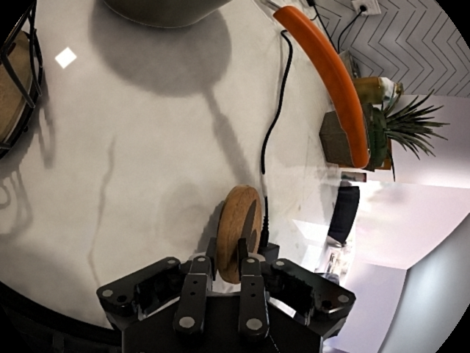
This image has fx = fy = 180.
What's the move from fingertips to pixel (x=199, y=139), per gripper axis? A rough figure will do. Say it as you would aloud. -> Left three centimetres, then up ten centimetres, then forward four centimetres.
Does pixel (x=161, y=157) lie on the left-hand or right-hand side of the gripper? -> Left.
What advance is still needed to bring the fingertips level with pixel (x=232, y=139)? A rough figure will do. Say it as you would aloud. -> Eight centimetres.
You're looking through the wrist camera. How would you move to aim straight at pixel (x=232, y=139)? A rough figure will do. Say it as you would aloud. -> Right zero centimetres, then up ten centimetres.
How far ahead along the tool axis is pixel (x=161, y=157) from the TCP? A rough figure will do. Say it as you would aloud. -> One centimetre.
